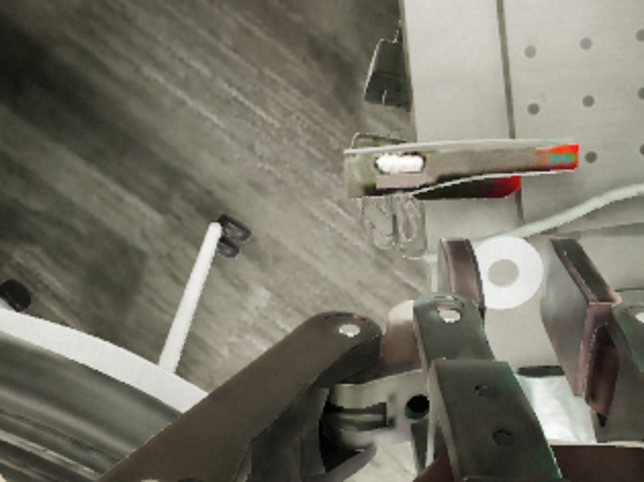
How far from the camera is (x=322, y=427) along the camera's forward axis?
130 millimetres

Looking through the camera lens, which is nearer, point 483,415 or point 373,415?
point 483,415

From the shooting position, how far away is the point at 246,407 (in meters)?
0.103

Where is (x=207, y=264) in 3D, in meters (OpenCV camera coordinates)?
(-0.172, 0.036, 1.057)

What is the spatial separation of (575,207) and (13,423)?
1.545 feet

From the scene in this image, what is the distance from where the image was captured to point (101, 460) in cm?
57.5

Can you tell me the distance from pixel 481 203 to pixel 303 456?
249mm

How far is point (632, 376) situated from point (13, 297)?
113.8 cm

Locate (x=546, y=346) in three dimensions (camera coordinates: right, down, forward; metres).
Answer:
(0.114, 0.054, 0.352)

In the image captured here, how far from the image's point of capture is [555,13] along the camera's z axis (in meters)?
0.312

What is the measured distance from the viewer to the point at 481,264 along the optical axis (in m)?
0.168

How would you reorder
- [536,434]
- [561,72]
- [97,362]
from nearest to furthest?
[536,434]
[561,72]
[97,362]

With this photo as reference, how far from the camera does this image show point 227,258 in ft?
3.585

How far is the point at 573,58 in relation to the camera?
315 millimetres

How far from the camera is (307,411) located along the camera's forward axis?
0.360 ft

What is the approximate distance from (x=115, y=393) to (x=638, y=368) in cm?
57.9

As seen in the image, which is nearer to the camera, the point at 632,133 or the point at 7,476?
the point at 632,133

